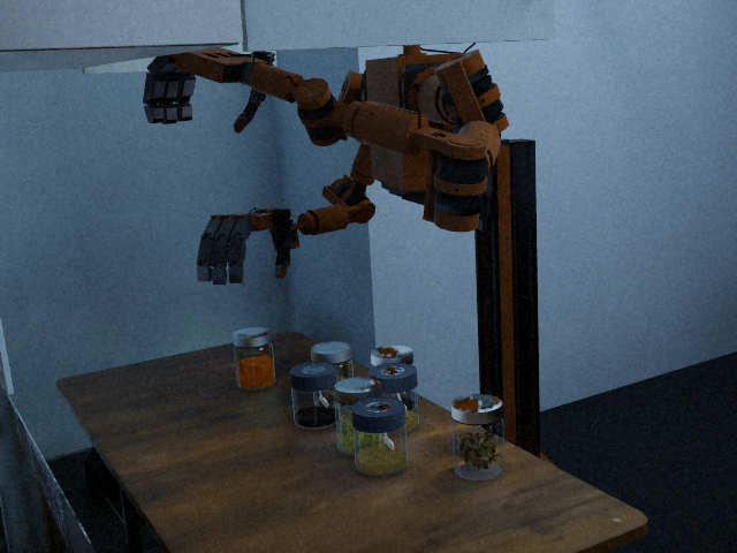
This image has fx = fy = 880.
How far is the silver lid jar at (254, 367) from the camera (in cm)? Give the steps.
Real size ≈ 9.0 cm
Endpoints: (253, 348), (257, 389)
Apparent size = sqrt((257 - 253)^2 + (389 - 348)^2) = 41 px
Depth = focal length * real size / apparent size = 880 * 9.0 / 41 = 193.2 cm
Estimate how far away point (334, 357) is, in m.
1.698
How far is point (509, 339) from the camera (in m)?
2.200
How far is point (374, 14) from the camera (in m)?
1.145
